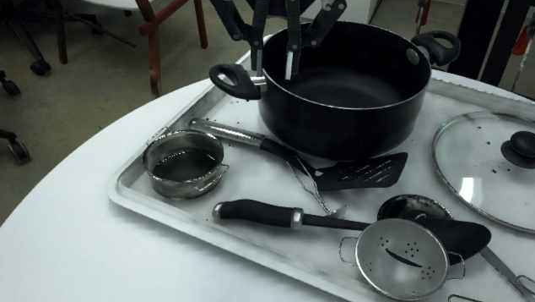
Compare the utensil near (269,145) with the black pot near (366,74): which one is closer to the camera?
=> the utensil
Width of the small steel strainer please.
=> 4in
